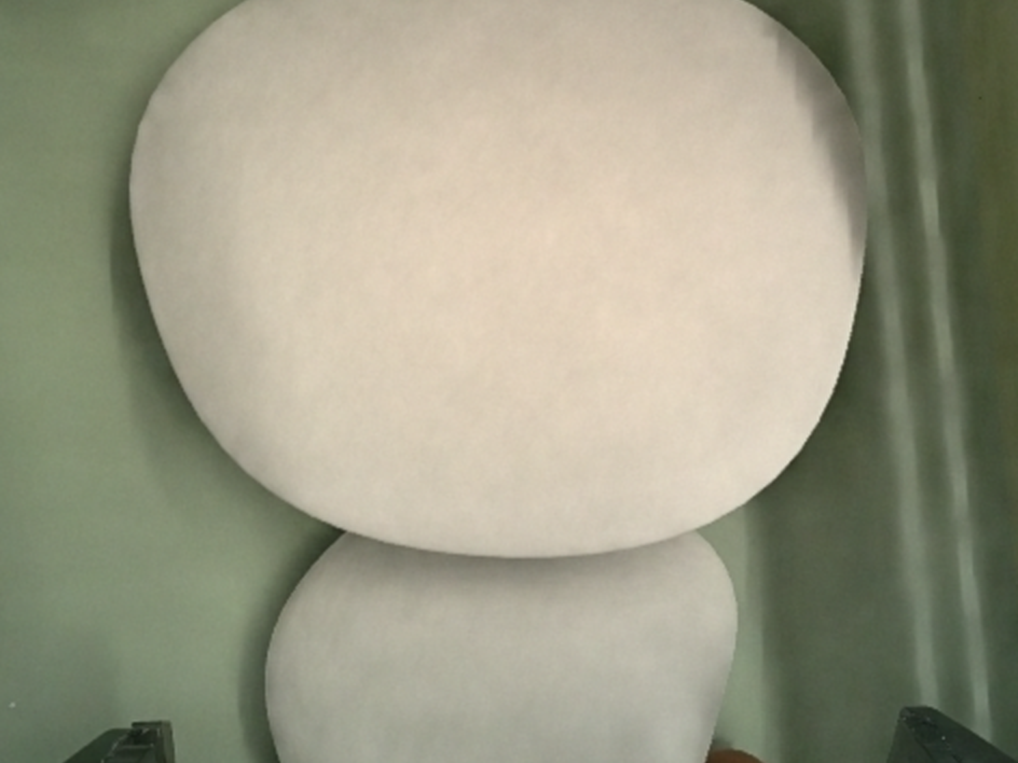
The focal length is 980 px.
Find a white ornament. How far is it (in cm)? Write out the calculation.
Position in the image: (557, 248)
Endpoints: (179, 379), (836, 379)
Apparent size = 836 - 179 = 657 px
Real size ≈ 6.3 cm
Distance = focal length * real size / apparent size = 980 * 6.3 / 657 = 9.4 cm
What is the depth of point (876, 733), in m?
0.119
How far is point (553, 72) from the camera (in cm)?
10.0
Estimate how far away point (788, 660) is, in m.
0.118
